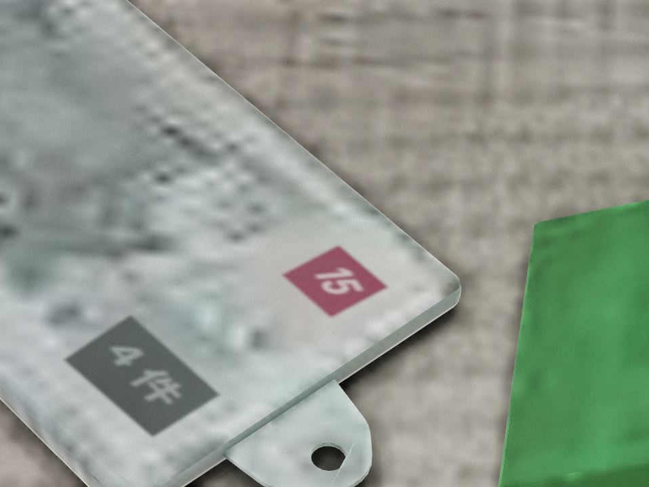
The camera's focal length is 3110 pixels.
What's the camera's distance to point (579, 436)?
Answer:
0.527 m
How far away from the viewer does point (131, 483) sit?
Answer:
0.522 m
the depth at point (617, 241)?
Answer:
0.557 m
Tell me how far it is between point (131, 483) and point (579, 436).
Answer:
0.076 m
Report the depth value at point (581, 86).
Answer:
0.605 m
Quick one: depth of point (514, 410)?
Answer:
0.538 m
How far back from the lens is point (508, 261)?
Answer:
0.572 m
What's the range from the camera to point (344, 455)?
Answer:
0.539 m
